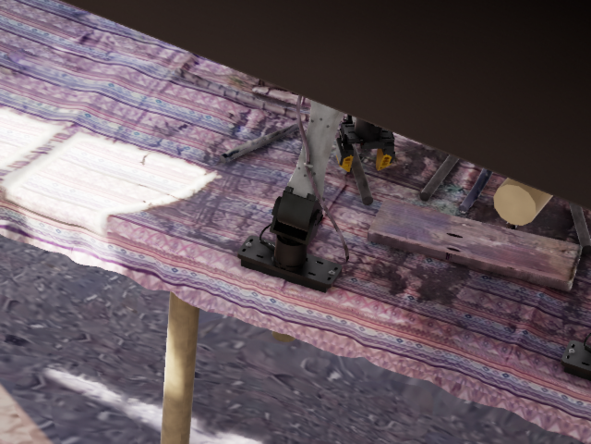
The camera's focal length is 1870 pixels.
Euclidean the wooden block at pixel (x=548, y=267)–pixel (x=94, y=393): 1.29 metres
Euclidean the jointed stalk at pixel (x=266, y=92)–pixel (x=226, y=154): 0.26 metres
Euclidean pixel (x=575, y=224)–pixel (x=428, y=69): 1.76 metres
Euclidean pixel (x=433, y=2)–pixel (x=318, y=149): 1.30 metres
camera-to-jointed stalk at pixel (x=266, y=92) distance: 4.12 metres
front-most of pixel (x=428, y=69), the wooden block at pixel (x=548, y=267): pixel (x=428, y=69)
